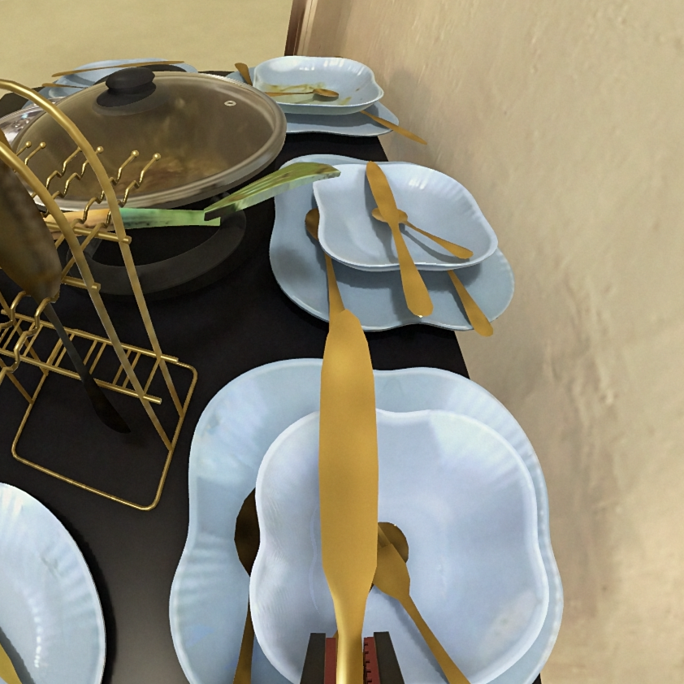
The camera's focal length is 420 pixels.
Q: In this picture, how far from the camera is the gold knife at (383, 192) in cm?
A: 40.3 centimetres
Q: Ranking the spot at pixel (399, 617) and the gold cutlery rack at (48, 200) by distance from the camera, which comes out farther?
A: the spot at pixel (399, 617)
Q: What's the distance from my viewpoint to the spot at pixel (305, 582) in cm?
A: 21.6 centimetres
